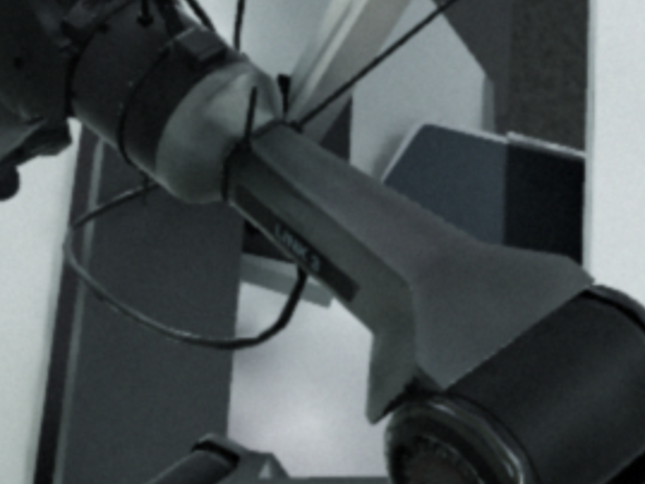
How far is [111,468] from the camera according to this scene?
1075 millimetres

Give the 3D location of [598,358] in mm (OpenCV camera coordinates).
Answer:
(91, 39, 685)

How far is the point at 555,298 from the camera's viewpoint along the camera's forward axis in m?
0.699

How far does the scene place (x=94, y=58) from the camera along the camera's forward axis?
757 millimetres

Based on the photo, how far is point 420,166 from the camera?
1.270m

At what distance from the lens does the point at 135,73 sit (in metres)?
0.747

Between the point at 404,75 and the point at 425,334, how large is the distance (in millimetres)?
663

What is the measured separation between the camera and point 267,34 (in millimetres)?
1300

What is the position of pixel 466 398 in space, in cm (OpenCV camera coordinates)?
(4.7, 5.1, 66.8)

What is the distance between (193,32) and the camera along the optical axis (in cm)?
74.6

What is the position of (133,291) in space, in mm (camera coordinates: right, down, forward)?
(-106, 27, 1135)

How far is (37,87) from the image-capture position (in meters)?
0.775

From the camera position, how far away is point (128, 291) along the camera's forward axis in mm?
1134
